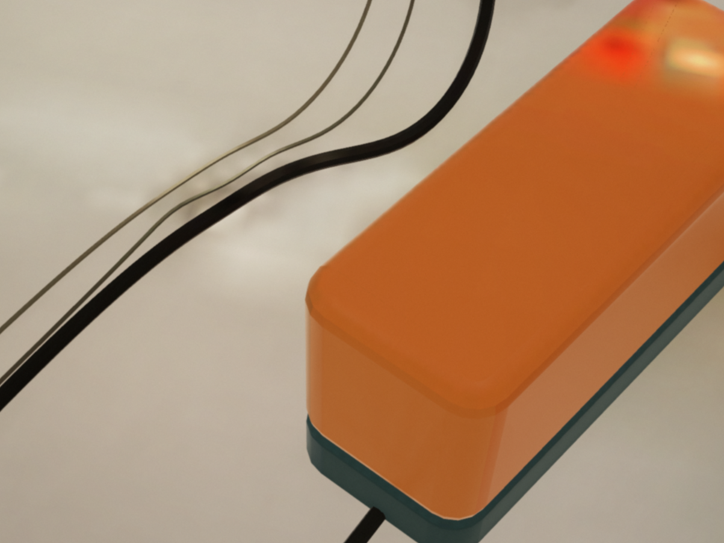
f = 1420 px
The image puts the orange box at pixel (x=557, y=277) at a depth of 44.5 cm.
The camera sees the spot at pixel (x=315, y=351) at a depth of 45.8 cm.
The camera sees the spot at pixel (x=362, y=312) at a depth of 43.6 cm.
The image puts the spot at pixel (x=575, y=232) at a depth of 45.6 cm.
Seen from the camera, the spot at pixel (x=470, y=513) lies at a depth of 48.0 cm.
The estimated distance from the spot at pixel (x=315, y=351) to the orange box at pixel (x=557, y=277) is 8.1 cm.
Relative to the camera, the spot at pixel (x=501, y=136) sits at a depth of 47.8 cm.
